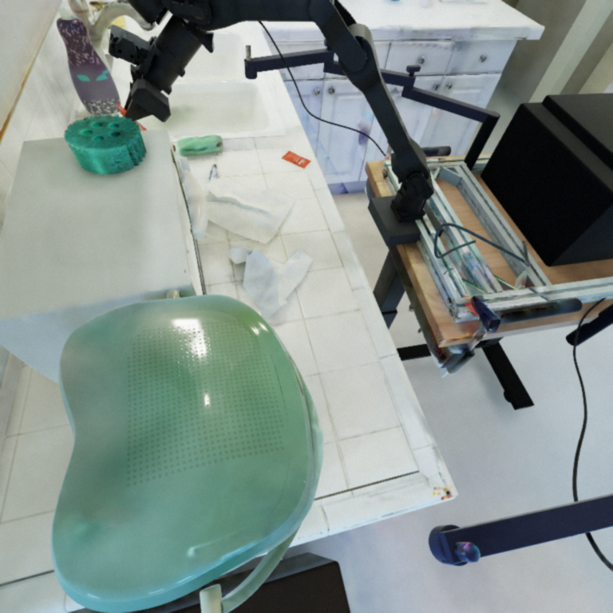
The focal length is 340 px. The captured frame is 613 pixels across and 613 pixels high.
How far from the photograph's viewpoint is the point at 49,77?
2.765 ft

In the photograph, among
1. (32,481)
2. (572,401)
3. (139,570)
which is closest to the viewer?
(139,570)

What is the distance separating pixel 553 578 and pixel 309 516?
1302 mm

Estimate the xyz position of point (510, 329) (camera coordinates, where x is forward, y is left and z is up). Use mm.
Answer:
(728, -431, -48)

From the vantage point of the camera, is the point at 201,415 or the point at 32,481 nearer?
the point at 201,415

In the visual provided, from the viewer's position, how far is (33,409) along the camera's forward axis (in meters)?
0.512

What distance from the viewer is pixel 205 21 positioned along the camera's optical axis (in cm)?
54.2

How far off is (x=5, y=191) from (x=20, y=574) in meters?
0.585

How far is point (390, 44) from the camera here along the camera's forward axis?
1600 mm

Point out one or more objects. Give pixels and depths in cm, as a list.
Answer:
- green curved lid [201, 464]: 27.1 cm
- white crumpled paper towel [271, 283]: 65.4 cm
- green round scrubber [121, 136]: 50.7 cm
- dish soap [88, 81]: 90.0 cm
- white flat paper towel [243, 217]: 75.6 cm

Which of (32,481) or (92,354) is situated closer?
(92,354)

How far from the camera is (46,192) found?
0.484 m

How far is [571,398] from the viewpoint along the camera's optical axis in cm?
157.5

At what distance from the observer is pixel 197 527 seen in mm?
258

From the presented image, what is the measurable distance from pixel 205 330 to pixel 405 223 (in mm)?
630

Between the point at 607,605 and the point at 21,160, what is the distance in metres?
1.999

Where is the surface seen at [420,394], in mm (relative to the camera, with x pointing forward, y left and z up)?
(1535, -507, -393)

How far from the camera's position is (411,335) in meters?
1.706
